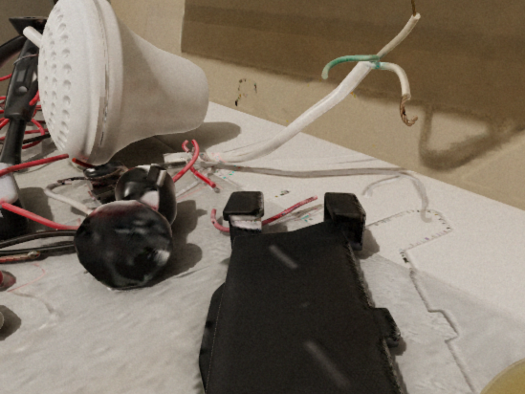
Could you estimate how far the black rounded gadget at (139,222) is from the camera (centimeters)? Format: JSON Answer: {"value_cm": 17.1}
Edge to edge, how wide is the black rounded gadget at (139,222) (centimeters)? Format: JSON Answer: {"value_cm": 3.9}
